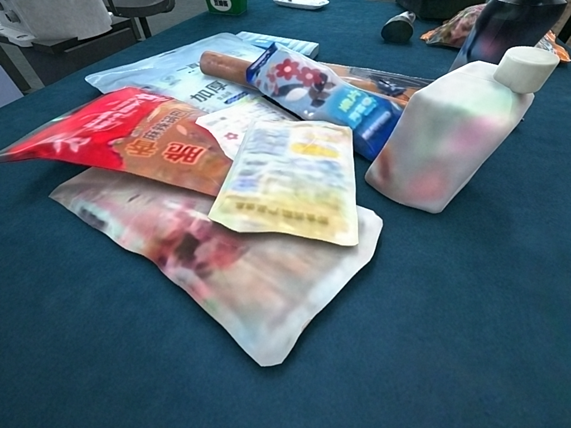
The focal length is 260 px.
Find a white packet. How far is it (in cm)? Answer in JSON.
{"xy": [228, 135], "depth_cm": 23.8}
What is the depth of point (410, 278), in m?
0.17
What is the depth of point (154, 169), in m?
0.20
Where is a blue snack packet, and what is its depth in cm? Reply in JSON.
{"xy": [311, 84], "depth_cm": 26.3}
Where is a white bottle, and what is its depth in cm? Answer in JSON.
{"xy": [420, 158], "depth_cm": 18.3}
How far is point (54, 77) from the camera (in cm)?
50.2
